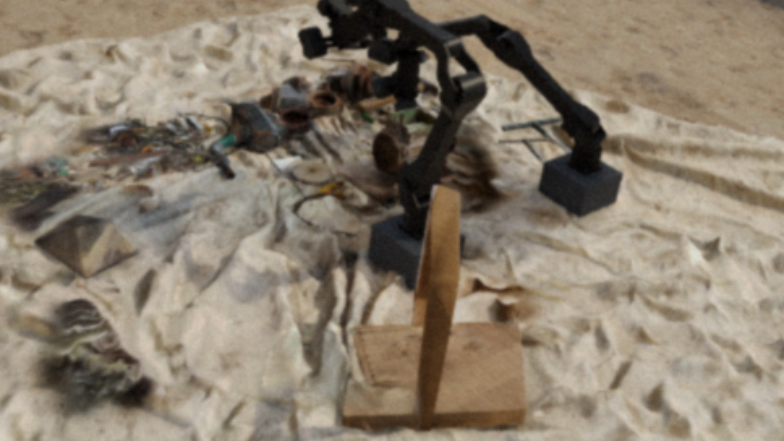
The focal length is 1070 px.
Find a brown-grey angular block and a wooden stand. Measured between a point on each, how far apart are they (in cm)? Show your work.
Brown-grey angular block: pixel (75, 244), depth ≈ 210.8 cm
Wooden stand: pixel (399, 391), depth ≈ 190.4 cm
Difference in the image plane ≈ 70.9 cm
Depth difference = 210.8 - 190.4 = 20.4 cm
Distance = sqrt(difference in the image plane^2 + depth difference^2) = sqrt(70.9^2 + 20.4^2) = 73.8 cm
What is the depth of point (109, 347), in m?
1.90
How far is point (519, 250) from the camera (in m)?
2.41
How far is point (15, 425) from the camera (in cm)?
171.4
